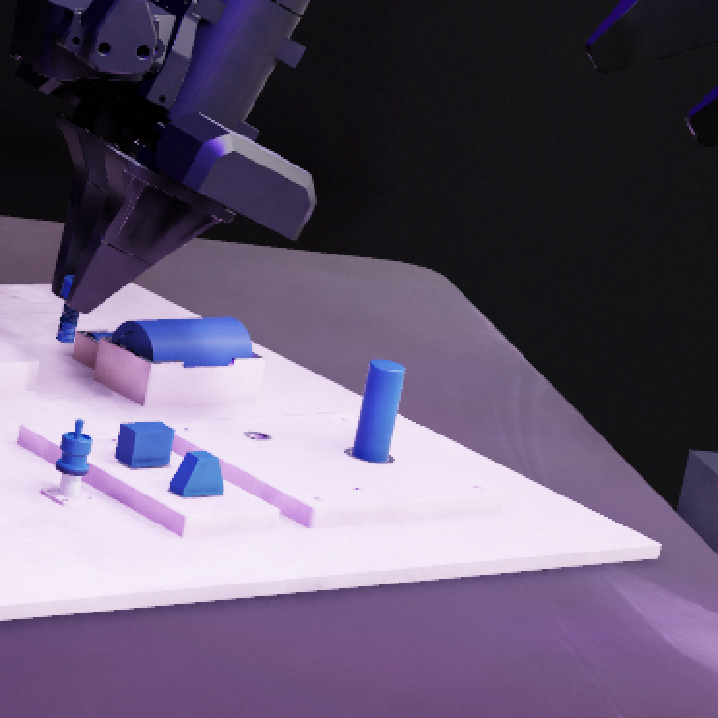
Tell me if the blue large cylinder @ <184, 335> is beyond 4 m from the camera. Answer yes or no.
No
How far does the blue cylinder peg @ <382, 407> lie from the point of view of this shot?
Around 1.65 m.
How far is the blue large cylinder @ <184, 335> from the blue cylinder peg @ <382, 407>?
Around 0.12 m, point to point.
